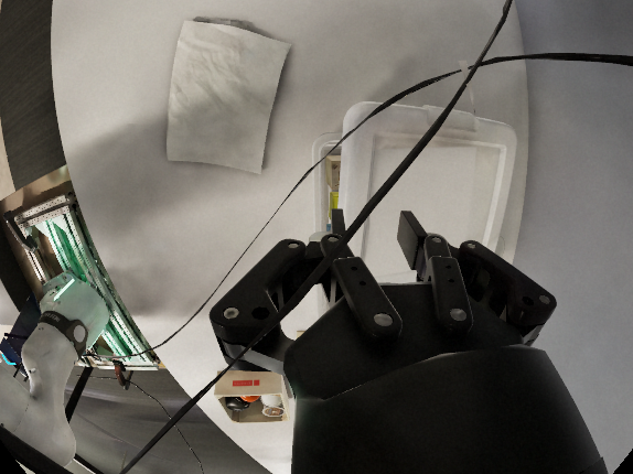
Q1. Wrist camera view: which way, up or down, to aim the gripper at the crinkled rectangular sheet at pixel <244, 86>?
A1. up

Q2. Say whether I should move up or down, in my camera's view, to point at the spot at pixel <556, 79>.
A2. up

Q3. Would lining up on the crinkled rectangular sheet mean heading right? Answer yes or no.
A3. No.

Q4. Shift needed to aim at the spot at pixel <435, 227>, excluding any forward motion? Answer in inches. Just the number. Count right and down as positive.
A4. 3, 2

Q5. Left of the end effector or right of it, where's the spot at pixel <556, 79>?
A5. right

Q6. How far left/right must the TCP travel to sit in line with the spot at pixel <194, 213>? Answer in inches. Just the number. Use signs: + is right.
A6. -8

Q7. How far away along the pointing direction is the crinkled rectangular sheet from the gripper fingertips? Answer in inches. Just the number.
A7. 6

